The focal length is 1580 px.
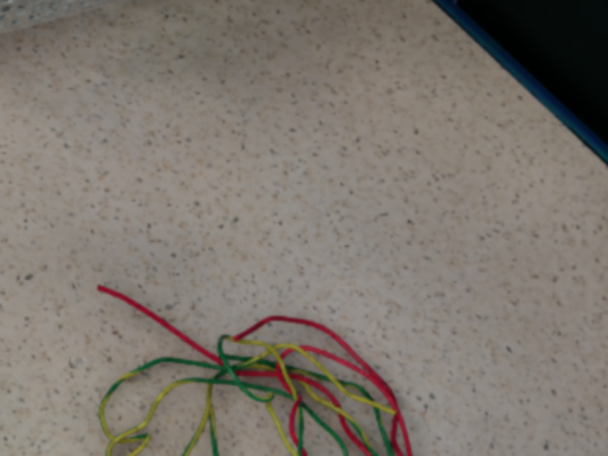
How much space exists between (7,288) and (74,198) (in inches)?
3.21

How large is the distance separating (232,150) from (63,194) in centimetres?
12.1

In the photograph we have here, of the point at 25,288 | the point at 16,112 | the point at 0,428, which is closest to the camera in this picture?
the point at 0,428

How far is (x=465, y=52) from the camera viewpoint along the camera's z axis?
3.821 ft

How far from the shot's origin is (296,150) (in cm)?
106.6

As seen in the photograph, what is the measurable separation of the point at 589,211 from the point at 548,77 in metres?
0.12

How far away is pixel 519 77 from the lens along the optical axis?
1.17 meters

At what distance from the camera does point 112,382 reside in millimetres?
923

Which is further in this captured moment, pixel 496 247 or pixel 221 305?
pixel 496 247

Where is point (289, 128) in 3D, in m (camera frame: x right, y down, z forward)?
(-0.010, -0.068, 1.075)

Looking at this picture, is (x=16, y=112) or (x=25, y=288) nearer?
(x=25, y=288)

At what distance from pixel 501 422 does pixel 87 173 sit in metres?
0.30

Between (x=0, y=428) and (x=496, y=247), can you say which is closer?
(x=0, y=428)

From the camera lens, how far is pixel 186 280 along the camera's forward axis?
97.9 cm

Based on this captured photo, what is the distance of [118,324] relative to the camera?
0.95 meters

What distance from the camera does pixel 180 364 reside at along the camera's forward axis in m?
0.94

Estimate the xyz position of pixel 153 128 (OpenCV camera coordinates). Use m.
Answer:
(-0.098, -0.065, 1.044)

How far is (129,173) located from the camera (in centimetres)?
101.7

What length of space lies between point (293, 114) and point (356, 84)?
6.0cm

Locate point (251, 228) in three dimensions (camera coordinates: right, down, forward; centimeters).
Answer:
(-3.4, 0.1, 101.6)

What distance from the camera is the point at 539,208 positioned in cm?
109.3

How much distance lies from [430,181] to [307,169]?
0.09 m

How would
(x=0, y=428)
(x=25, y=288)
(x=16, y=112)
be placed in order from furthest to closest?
(x=16, y=112) > (x=25, y=288) > (x=0, y=428)
